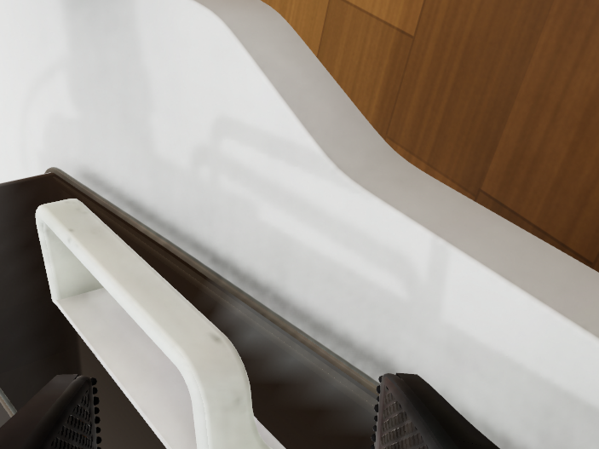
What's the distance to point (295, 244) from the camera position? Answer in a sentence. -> Looking through the camera, point (295, 244) is about 22.1 centimeters away.
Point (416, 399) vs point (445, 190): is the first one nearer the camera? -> Yes
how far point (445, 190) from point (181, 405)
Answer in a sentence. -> The straight-line distance between point (445, 190) and point (181, 405) is 9.0 centimeters.
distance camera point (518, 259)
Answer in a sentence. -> From where the picture was taken, point (518, 259) is about 17.4 centimeters away.
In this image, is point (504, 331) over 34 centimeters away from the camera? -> No
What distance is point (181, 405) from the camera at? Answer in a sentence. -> Seen from the camera, point (181, 405) lies at a depth of 17.7 centimeters.
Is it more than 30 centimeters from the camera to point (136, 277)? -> No
